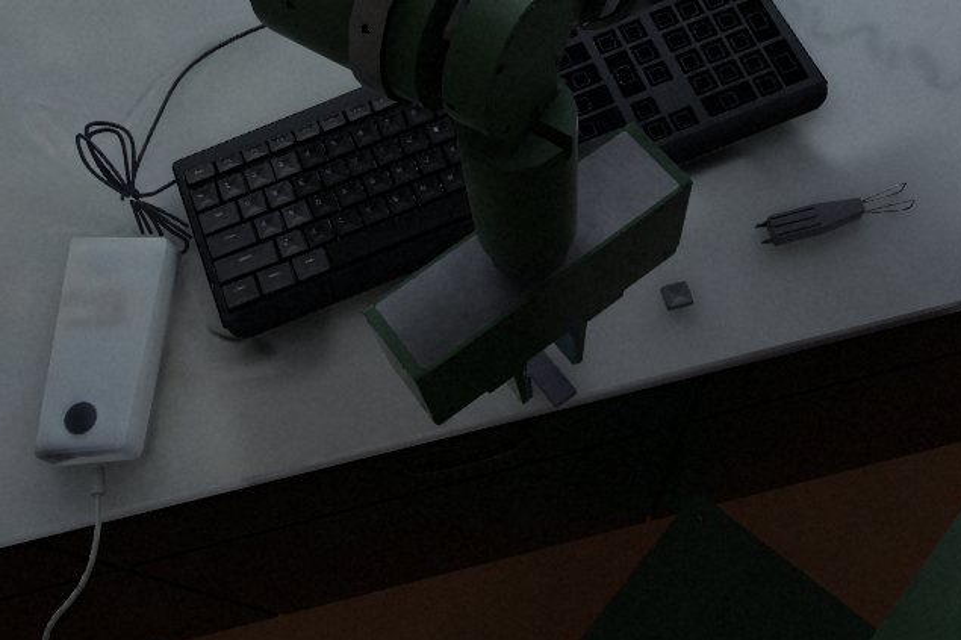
Find the depth of the dark grey cable at (133, 156). Give it in centimetres.
The depth is 63.2 centimetres.
the white power bank at (105, 392) how wide
Give it in centimetres.
It's about 6.8 centimetres across.
How long would the white power bank at (105, 392) be if I held it up to a ruler in centimetres?
About 15.0 centimetres, I think.
